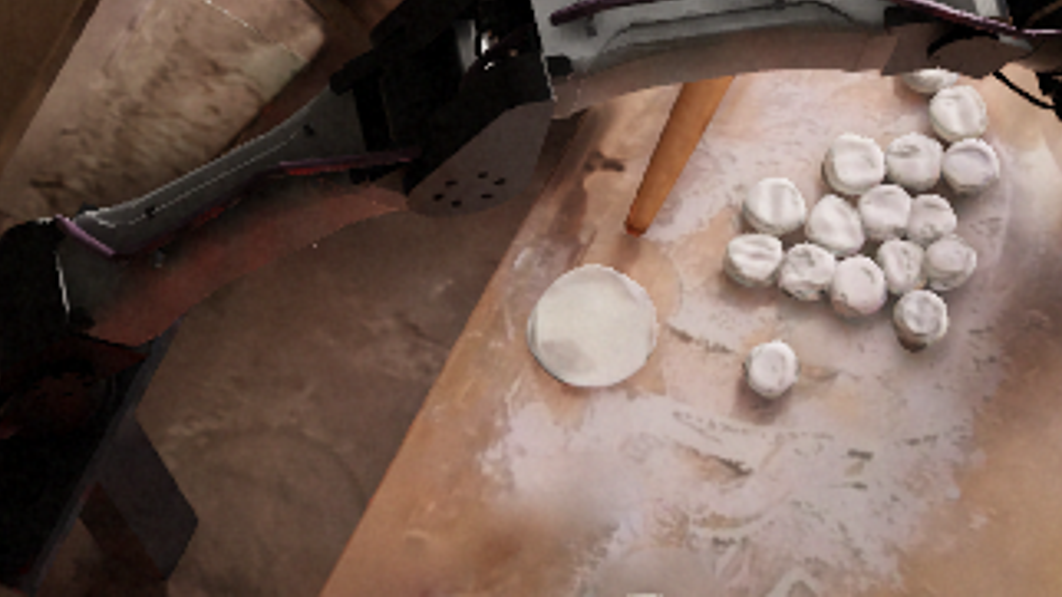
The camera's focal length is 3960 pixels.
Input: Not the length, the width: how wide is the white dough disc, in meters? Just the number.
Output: 0.07
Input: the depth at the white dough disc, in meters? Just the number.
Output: 2.18
